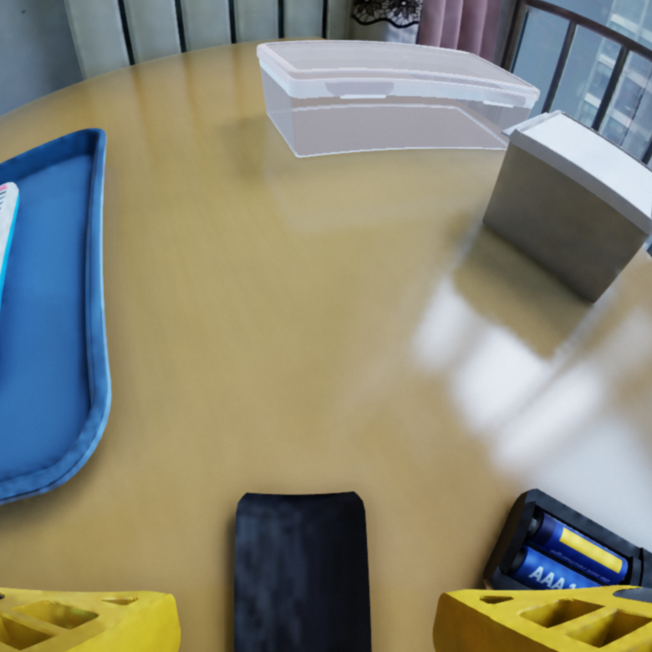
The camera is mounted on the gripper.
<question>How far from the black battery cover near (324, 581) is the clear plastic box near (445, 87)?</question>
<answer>256 mm</answer>
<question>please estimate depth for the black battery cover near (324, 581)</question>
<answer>89 mm</answer>
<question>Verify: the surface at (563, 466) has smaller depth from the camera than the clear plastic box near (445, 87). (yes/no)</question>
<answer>yes</answer>
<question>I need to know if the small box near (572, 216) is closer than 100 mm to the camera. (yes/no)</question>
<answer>no</answer>
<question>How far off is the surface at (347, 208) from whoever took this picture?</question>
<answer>190 mm</answer>
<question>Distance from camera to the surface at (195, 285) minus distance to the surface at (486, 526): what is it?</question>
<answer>50 mm</answer>
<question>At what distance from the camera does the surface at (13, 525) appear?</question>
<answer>86 mm</answer>
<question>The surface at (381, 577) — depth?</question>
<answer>92 mm</answer>
